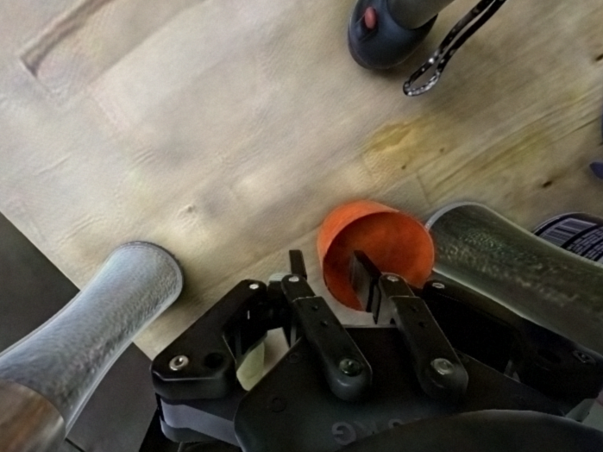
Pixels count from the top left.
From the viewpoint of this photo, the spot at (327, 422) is 61 mm away.
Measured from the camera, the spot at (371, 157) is 210 mm away.
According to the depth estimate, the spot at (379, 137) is 206 mm from the camera.
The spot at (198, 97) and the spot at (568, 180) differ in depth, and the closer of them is the spot at (198, 97).
